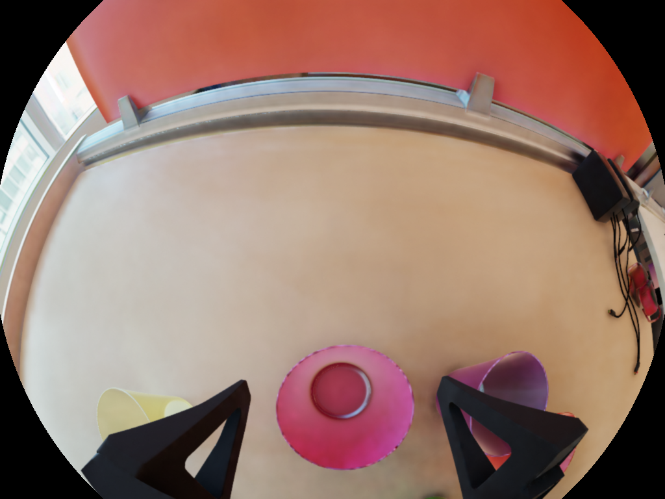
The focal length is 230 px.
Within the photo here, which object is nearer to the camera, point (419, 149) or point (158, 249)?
point (158, 249)

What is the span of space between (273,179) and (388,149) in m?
0.173

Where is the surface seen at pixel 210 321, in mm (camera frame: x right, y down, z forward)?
(-124, 74, 208)

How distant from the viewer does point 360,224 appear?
0.258m

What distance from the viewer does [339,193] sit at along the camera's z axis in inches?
10.95

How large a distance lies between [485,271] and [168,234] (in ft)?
1.303

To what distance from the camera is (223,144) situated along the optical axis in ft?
1.081

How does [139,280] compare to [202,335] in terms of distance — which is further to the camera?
[139,280]

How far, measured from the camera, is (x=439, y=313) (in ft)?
0.698

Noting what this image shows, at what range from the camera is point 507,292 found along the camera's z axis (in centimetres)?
21.9

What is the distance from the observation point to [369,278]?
0.230 m

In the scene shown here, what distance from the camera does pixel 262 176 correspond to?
29.3 cm

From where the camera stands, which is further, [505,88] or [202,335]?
[505,88]

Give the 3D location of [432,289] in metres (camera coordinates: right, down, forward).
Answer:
(0.103, 0.041, 0.224)

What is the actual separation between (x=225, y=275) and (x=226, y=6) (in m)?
0.380

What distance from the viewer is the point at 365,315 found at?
21.4cm

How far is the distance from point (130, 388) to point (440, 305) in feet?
1.199

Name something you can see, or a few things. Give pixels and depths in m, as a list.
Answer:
- black box [585,178]: 0.287 m
- pink plastic cup [337,392]: 0.180 m
